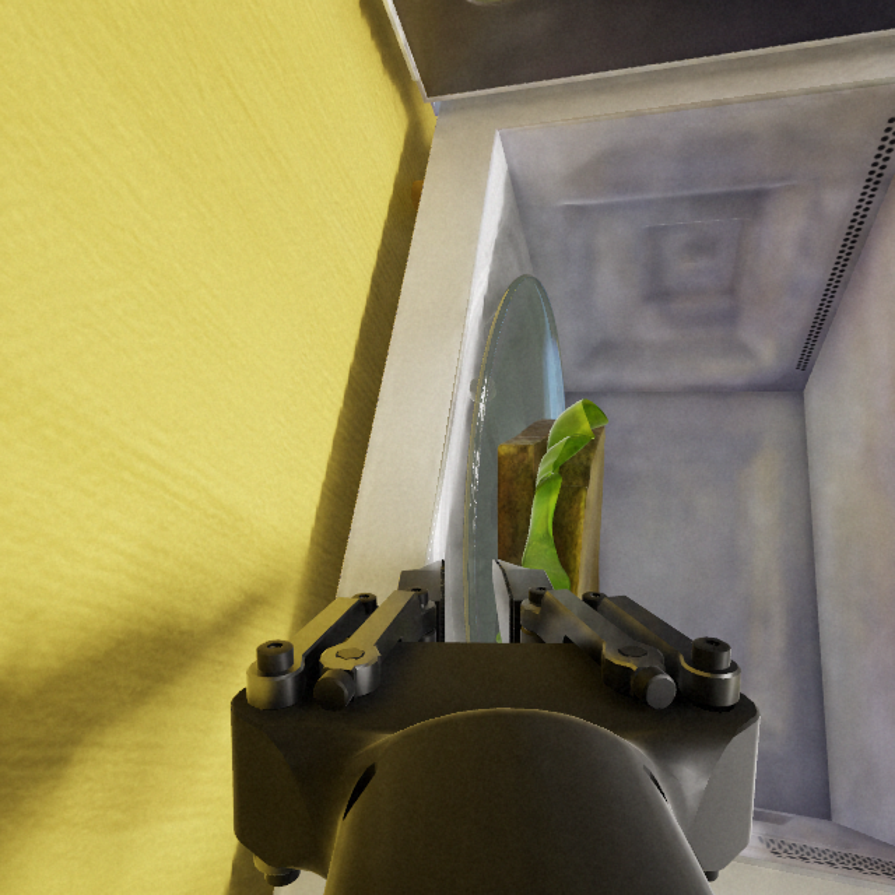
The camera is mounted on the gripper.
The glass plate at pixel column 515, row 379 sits 13.0 centimeters from the gripper's fingertips.
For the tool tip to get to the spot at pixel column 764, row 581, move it 20.4 centimeters to the right, 7.1 centimeters down and 19.6 centimeters forward.
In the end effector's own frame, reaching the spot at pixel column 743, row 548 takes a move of 19.7 centimeters to the right, 5.4 centimeters down and 21.3 centimeters forward.
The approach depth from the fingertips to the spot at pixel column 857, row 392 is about 11.8 centimeters.
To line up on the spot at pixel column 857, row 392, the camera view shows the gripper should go up.
